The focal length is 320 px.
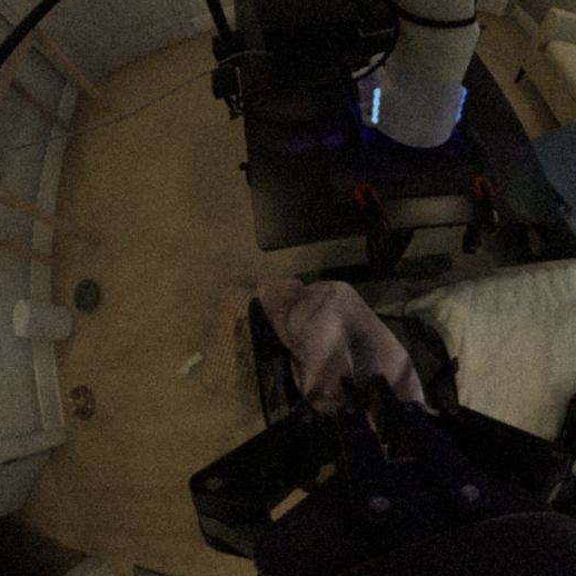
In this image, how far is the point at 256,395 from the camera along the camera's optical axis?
3.748 ft

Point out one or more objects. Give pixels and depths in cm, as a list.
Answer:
- pale grey cylinder [38,317]: 116.3 cm

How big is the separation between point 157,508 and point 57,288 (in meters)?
1.271

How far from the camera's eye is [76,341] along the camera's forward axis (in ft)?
4.506

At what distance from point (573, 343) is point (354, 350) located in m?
0.654

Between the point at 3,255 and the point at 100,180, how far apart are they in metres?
0.678

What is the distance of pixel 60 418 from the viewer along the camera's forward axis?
1.283m

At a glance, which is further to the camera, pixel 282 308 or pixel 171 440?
pixel 171 440

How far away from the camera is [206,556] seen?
1062mm

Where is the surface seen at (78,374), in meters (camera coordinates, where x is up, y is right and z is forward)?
(-0.392, -1.070, 1.336)

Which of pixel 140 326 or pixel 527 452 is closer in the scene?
pixel 527 452

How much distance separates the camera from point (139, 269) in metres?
1.391

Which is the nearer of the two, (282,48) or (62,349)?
(282,48)

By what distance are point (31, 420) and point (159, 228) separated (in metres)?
1.136

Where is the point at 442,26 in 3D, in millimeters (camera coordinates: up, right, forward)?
(298, 160, 243)

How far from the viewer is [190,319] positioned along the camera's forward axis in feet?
4.267

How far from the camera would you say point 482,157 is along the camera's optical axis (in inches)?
19.32

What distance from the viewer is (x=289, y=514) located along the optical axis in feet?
0.217
